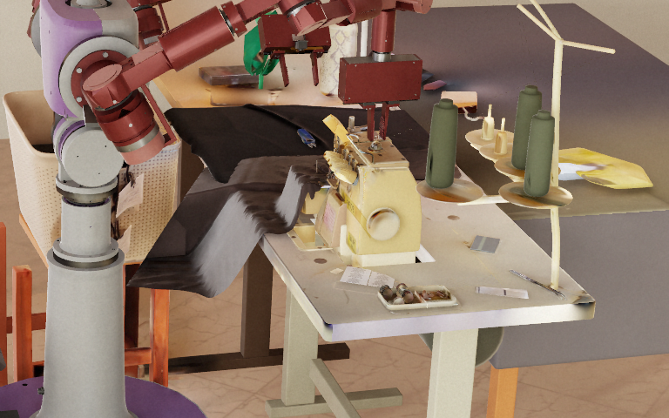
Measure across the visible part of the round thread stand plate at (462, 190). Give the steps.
True span ≈ 12.8 cm
Opposite edges: (416, 191), (483, 191)
Span in pixels = 483 − 416 = 67 px
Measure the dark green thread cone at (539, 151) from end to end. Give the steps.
True span ≈ 16.9 cm
Opposite edges: (535, 196), (544, 109)
Span in pixels = √((544 − 535)² + (196 − 109)²) = 87 px
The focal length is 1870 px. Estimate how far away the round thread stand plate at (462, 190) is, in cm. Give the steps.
Depth = focal length × true span / span in pixels = 1870 × 12.8 / 67 = 357.3 cm
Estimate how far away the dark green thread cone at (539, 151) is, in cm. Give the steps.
Depth = focal length × true span / span in pixels = 1870 × 16.9 / 87 = 363.3 cm
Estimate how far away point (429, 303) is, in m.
3.566
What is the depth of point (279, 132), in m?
4.421
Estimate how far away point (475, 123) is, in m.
4.685
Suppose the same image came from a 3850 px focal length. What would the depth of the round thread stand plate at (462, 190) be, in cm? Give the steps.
Depth = focal length × true span / span in pixels = 3850 × 12.8 / 67 = 735.5 cm
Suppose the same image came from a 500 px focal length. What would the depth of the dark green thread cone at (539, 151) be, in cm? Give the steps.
Depth = focal length × true span / span in pixels = 500 × 16.9 / 87 = 97.1 cm
